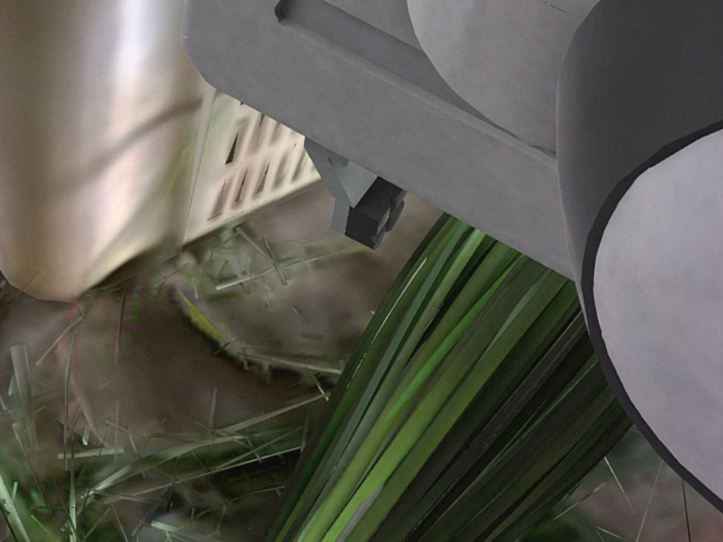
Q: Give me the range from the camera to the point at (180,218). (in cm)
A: 70.0
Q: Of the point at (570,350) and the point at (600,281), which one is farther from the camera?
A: point at (570,350)
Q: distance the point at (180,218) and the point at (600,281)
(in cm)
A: 51.6
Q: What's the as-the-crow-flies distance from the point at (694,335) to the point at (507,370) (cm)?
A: 46.1
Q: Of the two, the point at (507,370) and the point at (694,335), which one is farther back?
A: point at (507,370)
